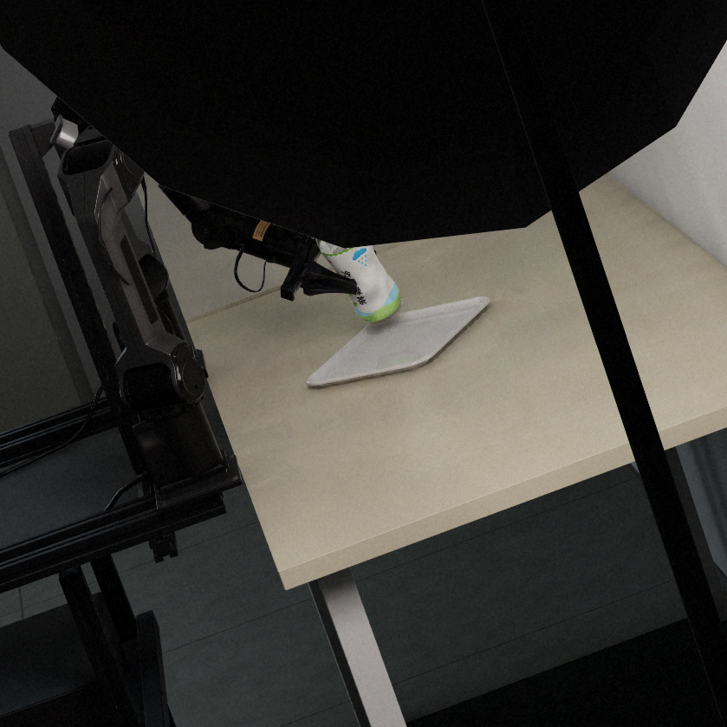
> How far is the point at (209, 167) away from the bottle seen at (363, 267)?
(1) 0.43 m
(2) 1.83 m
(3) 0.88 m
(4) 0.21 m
2
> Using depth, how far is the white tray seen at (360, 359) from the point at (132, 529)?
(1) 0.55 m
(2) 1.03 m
1
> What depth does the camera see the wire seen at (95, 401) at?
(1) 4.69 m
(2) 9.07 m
1
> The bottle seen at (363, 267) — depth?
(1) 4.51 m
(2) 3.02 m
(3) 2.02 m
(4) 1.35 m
1
